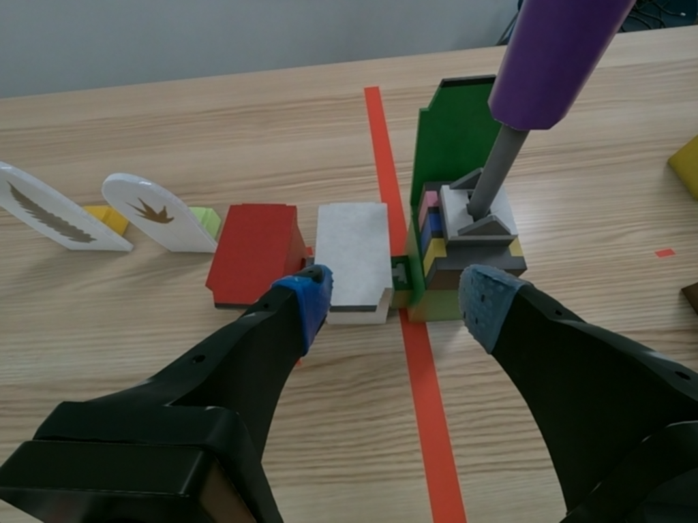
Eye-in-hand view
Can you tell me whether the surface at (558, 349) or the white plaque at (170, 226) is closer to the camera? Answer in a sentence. The surface at (558, 349) is nearer the lens.
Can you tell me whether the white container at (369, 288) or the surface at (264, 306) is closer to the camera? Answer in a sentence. The surface at (264, 306) is nearer the lens.
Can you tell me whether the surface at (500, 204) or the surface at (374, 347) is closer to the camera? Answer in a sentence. The surface at (500, 204) is nearer the lens.
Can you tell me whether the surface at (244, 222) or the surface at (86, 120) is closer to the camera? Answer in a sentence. The surface at (244, 222) is nearer the lens.
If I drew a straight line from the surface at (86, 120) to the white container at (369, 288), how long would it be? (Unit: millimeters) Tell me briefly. ~463 millimeters
